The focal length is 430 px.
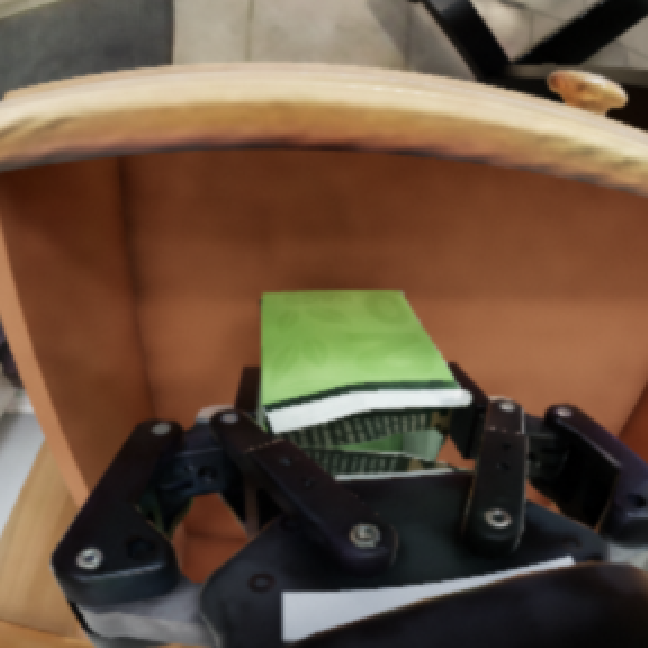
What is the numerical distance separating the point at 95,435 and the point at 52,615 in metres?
0.130

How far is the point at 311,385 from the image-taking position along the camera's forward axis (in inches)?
5.47

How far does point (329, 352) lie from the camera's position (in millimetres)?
155

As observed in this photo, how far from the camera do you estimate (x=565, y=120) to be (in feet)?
0.334

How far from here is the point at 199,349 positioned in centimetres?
28.4

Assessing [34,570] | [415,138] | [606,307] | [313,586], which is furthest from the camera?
[606,307]

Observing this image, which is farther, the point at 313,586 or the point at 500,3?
the point at 500,3

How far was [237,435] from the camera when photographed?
10.5 cm

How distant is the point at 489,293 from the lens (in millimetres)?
289

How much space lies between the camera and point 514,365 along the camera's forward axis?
32.7 centimetres

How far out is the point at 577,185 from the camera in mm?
254

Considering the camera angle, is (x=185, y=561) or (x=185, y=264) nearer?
(x=185, y=264)

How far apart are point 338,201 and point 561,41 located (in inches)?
29.62

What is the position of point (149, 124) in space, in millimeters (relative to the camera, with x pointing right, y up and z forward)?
(-41, 49, 90)

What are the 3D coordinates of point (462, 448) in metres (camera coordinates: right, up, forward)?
(0.048, -0.042, 0.138)

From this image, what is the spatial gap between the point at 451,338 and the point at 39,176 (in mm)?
273

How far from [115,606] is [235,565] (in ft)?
0.080

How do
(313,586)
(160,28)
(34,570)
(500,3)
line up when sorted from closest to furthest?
(313,586) < (34,570) < (160,28) < (500,3)

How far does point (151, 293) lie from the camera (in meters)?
0.258

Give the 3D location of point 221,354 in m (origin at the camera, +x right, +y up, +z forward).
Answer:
(-0.070, -0.021, 0.288)

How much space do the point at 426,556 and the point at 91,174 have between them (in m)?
0.206

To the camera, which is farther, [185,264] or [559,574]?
[185,264]
